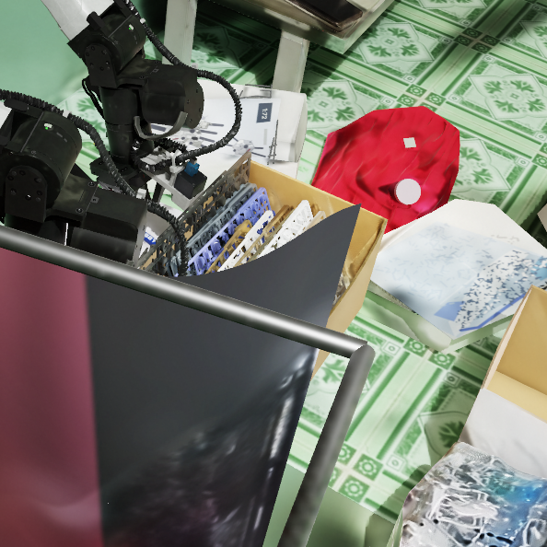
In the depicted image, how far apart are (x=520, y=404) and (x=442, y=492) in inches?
13.45

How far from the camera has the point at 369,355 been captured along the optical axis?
663mm

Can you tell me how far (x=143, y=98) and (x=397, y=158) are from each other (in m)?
0.858

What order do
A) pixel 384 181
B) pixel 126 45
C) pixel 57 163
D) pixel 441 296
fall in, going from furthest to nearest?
pixel 384 181, pixel 441 296, pixel 126 45, pixel 57 163

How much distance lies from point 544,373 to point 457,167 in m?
0.574

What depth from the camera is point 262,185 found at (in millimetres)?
1396

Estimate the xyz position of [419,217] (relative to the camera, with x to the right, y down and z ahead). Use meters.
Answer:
(0.266, -0.101, 1.973)

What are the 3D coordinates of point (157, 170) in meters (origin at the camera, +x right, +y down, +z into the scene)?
(-0.146, -0.130, 1.368)

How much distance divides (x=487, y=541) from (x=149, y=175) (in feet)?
2.013

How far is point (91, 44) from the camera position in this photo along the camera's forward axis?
4.182 feet

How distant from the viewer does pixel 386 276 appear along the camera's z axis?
69.53 inches

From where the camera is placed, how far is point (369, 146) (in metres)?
2.092

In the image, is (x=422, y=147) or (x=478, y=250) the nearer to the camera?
(x=478, y=250)

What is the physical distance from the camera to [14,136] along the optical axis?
93.7 centimetres

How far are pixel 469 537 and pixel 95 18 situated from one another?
29.97 inches

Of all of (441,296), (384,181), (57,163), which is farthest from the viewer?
(384,181)

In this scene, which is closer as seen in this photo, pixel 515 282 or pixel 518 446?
pixel 518 446

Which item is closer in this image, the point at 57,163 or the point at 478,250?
the point at 57,163

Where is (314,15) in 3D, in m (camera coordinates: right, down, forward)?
(0.075, -0.471, 1.975)

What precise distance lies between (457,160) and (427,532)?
0.972 meters

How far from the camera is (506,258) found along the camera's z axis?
71.64 inches

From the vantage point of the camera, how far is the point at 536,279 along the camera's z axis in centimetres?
179.2

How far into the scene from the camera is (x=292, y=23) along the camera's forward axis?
1.983m
